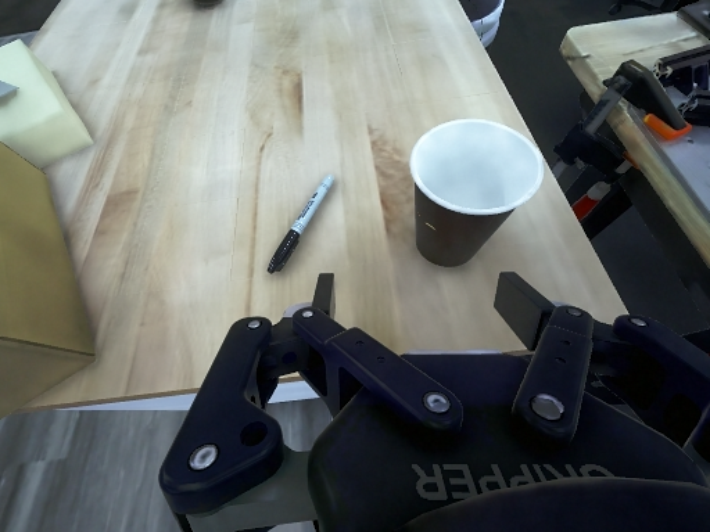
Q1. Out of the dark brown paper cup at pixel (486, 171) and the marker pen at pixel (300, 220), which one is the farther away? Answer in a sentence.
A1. Comparing the marker pen at pixel (300, 220) and the dark brown paper cup at pixel (486, 171), the more distant object is the marker pen.

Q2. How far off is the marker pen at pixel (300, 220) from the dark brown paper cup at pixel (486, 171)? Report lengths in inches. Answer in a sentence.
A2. distance from the dark brown paper cup at pixel (486, 171) to the marker pen at pixel (300, 220) is roughly 7.3 in

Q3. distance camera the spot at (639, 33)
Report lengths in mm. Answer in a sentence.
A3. The camera is separated from the spot at (639, 33) by 425 mm.

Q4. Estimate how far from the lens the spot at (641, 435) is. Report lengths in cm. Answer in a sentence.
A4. Along the camera's viewing axis, the spot at (641, 435) is 6.6 cm out.

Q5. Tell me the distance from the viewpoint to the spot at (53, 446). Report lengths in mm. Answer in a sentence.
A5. From the lens, the spot at (53, 446) is about 1059 mm away.

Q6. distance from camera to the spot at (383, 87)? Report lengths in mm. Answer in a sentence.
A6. The distance from the camera to the spot at (383, 87) is 419 mm.

